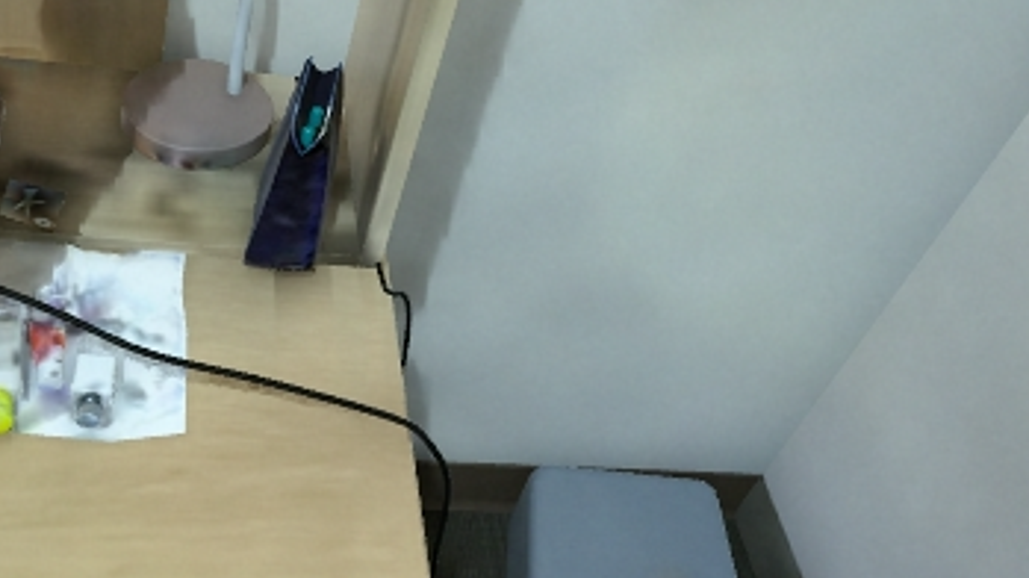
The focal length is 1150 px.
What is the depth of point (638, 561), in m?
1.533
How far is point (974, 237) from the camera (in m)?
1.343
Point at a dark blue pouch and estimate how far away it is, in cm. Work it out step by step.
Pixel: (287, 169)
Opposite edges: (278, 267), (319, 70)
Span in the image = √((319 − 278)² + (267 − 70)²) = 201 px
Real span ≈ 16.8 cm
Depth = focal length × real span / span in the image = 1150 × 16.8 / 201 = 96.1 cm
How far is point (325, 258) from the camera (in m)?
0.963
